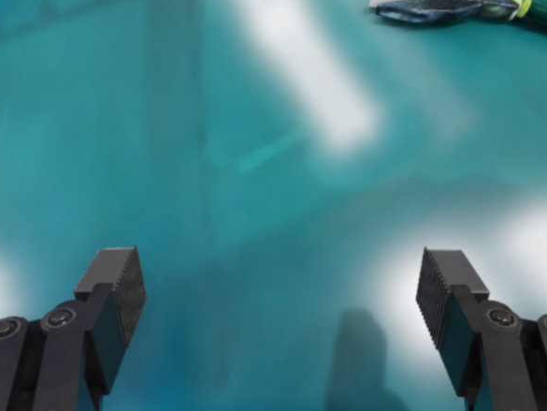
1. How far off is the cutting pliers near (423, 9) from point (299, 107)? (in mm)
65
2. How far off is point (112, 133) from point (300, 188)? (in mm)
73
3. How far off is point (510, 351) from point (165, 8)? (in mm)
181
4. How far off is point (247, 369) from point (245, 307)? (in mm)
19
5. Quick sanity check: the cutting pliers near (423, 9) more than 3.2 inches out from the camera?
yes
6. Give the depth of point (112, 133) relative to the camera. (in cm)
17.3
